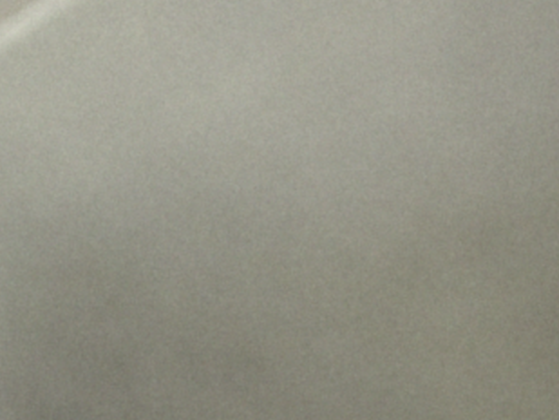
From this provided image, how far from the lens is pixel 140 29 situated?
243 mm

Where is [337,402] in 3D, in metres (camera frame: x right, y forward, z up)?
(0.016, 0.321, -0.053)

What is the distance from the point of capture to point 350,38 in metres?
0.25

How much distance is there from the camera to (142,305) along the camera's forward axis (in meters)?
0.29

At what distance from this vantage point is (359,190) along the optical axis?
10.82 inches

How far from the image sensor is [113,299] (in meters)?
0.29

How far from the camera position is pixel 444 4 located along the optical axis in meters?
0.24

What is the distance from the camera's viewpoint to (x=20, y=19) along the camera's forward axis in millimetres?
241

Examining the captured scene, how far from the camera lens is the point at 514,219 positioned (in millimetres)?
284

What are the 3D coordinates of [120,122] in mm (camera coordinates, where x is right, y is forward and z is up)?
(-36, 257, 20)

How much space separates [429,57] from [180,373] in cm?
11.4

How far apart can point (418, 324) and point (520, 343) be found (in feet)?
0.09

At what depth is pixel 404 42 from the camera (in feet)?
0.82

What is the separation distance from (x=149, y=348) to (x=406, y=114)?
95 millimetres

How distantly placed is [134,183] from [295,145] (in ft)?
0.13

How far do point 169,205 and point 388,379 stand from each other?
8.5cm

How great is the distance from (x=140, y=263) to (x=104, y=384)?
1.79 inches

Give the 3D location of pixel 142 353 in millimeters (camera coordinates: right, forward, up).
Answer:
(-37, 304, -38)
